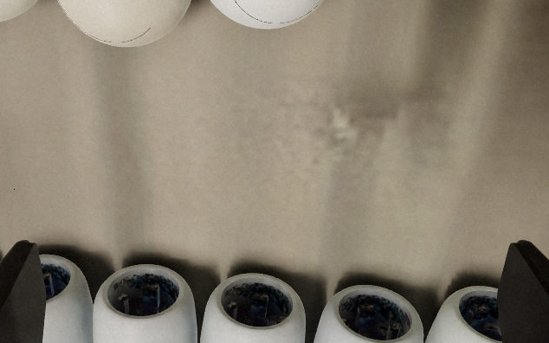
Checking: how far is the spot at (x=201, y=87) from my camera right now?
Its depth is about 0.364 metres.
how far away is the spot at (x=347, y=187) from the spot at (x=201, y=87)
Roughly 0.111 metres in a straight line.
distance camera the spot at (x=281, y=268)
Maybe 0.430 metres.
